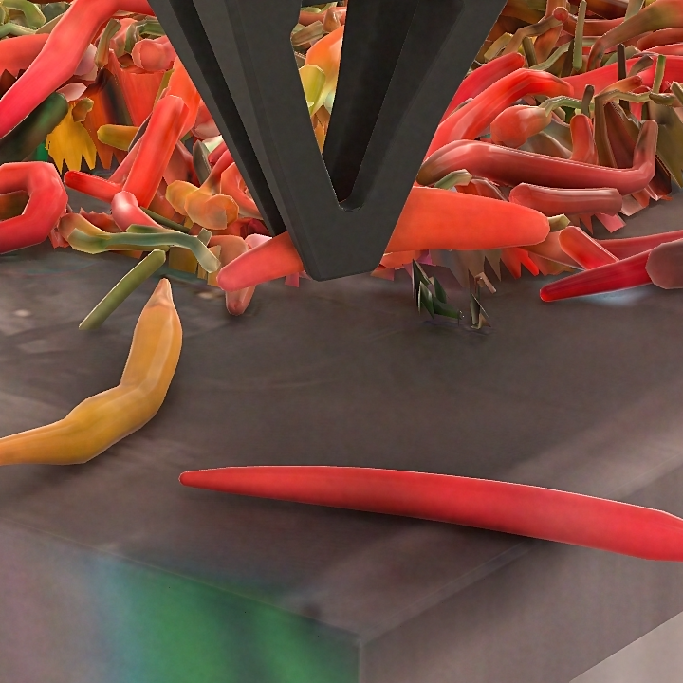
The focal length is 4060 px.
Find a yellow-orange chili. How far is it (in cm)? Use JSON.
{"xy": [85, 436], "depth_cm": 78.1}
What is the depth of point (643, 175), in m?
0.93
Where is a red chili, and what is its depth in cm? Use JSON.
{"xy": [489, 223], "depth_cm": 80.1}
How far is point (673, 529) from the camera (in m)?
0.74
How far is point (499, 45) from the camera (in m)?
0.99
